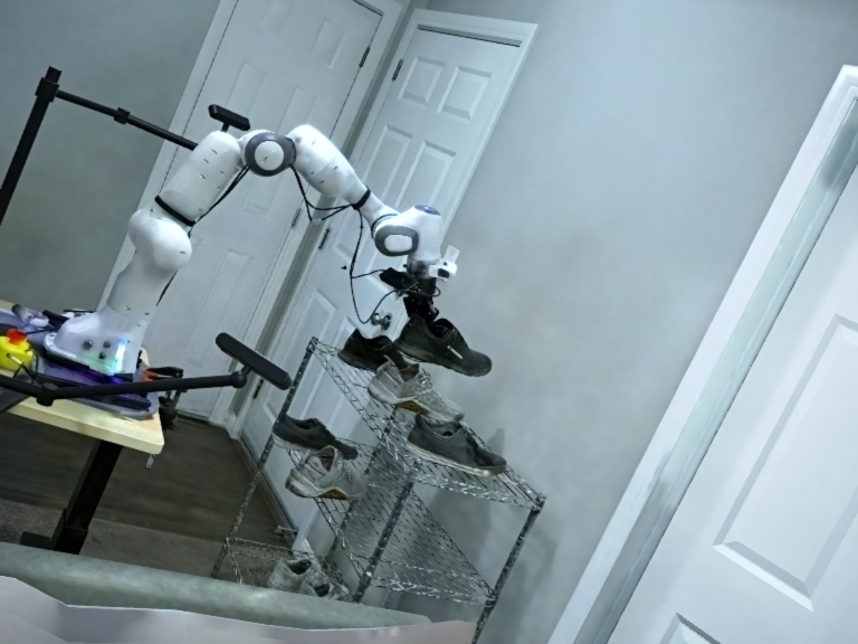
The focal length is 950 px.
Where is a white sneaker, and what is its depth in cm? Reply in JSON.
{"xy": [316, 476], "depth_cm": 254.2}
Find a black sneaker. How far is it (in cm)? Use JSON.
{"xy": [464, 359], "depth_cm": 258.6}
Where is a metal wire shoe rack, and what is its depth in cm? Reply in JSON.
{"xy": [362, 586], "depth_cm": 227.3}
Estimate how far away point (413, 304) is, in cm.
255.5
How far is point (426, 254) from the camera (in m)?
2.463
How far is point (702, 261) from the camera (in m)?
2.298
